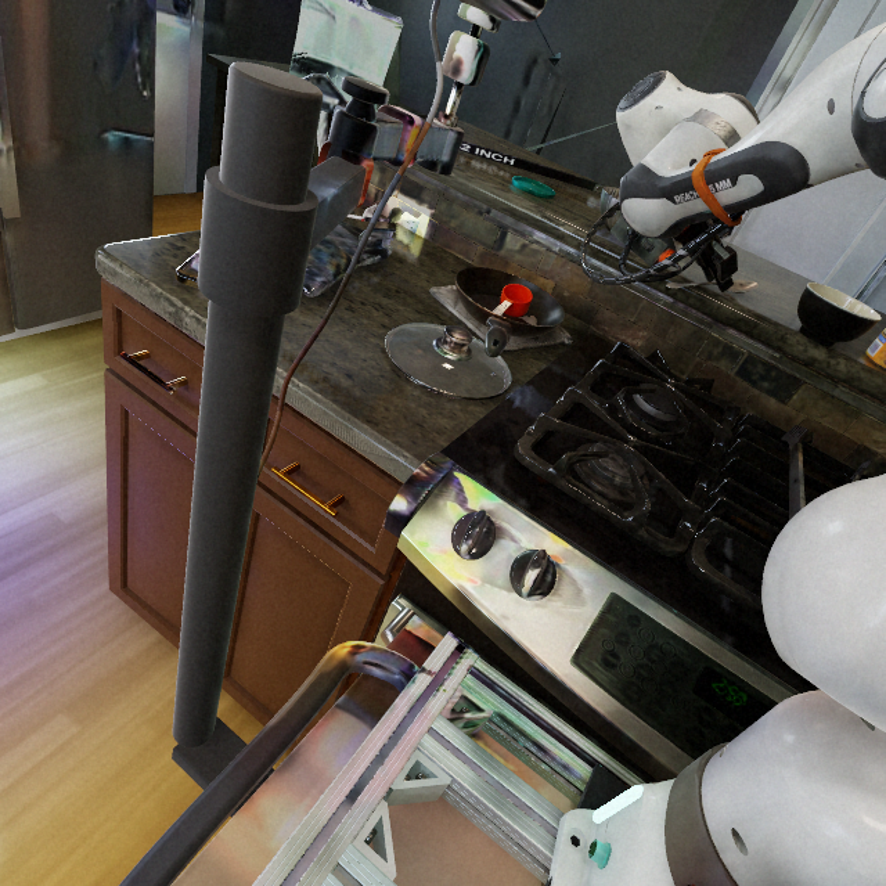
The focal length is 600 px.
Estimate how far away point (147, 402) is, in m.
0.937
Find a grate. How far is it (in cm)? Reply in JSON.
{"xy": [730, 493], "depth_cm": 75.5}
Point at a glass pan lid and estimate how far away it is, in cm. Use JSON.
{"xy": [458, 359], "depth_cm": 83.6}
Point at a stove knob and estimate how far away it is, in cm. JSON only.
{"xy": [469, 537], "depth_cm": 61.1}
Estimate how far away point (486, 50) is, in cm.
43.7
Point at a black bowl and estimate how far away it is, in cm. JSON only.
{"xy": [852, 317], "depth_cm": 86.6}
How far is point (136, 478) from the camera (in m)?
1.045
